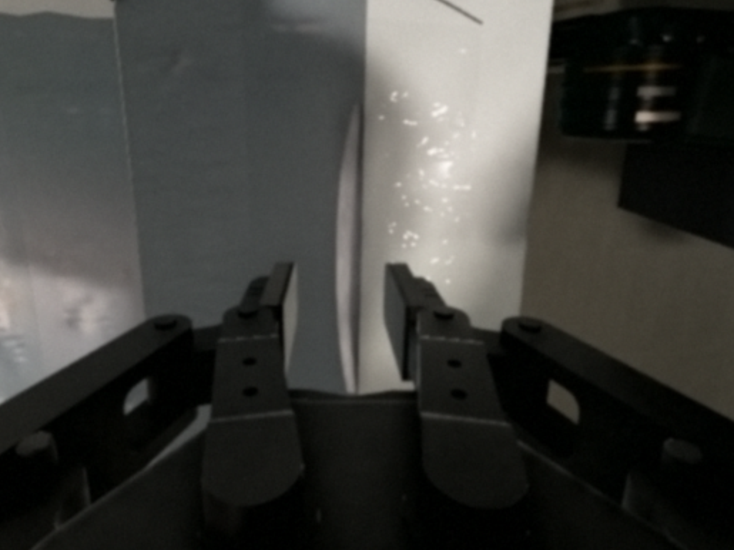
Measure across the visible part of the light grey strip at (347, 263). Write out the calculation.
Physical size ~ 12.2 cm
Edge pixels: (345, 383), (351, 115)
Apparent size = sqrt((351 - 345)**2 + (383 - 115)**2) = 268 px
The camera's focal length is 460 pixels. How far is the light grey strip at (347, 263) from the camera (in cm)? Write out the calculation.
Depth = focal length * physical size / apparent size = 460 * 12.2 / 268 = 20.9 cm
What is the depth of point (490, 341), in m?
0.109
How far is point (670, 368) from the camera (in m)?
1.042
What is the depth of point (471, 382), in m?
0.076
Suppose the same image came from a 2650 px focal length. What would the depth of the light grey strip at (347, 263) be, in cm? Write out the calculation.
Depth = focal length * physical size / apparent size = 2650 * 12.2 / 268 = 120.6 cm
